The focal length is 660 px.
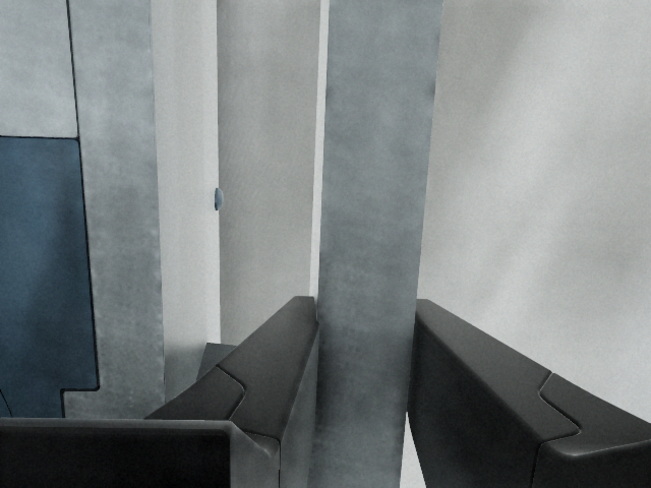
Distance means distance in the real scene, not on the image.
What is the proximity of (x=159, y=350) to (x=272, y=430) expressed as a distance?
40 mm

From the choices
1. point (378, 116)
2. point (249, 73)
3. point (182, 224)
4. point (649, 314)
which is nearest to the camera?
point (378, 116)

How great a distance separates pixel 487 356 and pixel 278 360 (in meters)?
0.027

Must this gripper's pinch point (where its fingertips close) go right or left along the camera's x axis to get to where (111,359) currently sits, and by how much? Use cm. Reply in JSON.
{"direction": "left", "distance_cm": 3.6}

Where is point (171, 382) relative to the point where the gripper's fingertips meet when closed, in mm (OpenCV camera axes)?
(-29, 8, -10)

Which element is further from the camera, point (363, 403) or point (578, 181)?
point (578, 181)

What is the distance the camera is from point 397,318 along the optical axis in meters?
0.097

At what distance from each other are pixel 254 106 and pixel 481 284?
8.1 centimetres

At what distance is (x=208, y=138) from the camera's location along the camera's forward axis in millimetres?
142

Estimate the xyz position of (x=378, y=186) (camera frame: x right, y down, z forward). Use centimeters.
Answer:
(0.7, -0.8, 9.1)

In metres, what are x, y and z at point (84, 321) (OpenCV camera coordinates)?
(-0.035, 0.011, 0.095)

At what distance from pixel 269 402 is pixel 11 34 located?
0.056 m

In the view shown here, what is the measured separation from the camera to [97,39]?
8.3 cm

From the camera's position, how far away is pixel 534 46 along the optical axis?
170 mm

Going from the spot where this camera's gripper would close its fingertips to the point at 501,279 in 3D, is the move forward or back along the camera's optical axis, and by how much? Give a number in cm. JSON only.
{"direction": "forward", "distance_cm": 7.6}

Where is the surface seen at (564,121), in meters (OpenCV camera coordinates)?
(0.064, -0.033, 0.177)

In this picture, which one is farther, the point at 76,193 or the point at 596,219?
the point at 596,219

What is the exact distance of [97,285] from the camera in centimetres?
9.3

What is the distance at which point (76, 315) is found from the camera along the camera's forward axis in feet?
0.311

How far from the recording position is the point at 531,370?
80 mm

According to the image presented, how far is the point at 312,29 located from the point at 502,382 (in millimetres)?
117

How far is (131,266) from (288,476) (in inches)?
1.54

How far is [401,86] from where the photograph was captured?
0.087 metres

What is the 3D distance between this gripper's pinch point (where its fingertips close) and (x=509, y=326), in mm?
95

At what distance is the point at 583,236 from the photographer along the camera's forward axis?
18.7 centimetres

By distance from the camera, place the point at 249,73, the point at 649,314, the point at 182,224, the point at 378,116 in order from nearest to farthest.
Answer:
the point at 378,116, the point at 182,224, the point at 249,73, the point at 649,314
